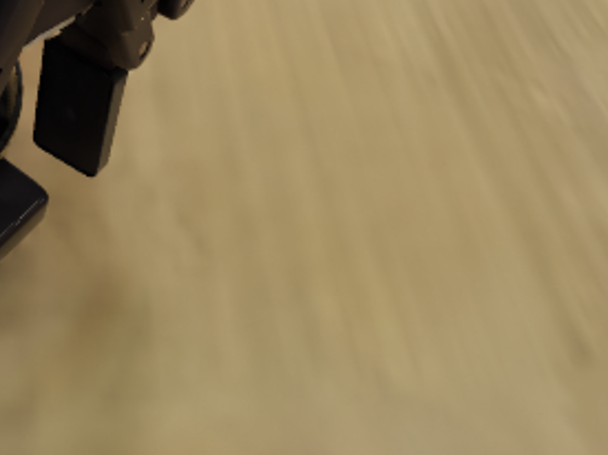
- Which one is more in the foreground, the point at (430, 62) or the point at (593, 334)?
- The point at (593, 334).
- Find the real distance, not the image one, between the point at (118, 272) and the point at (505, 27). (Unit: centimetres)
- 27.6 centimeters.
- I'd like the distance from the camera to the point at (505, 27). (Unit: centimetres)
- 47.4 centimeters.
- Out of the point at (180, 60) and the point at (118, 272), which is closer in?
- The point at (118, 272).
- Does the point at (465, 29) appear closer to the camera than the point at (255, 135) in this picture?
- No.
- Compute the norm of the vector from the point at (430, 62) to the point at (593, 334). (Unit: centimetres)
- 15.8 centimeters.
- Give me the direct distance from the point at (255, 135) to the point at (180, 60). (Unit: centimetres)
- 5.1 centimeters.
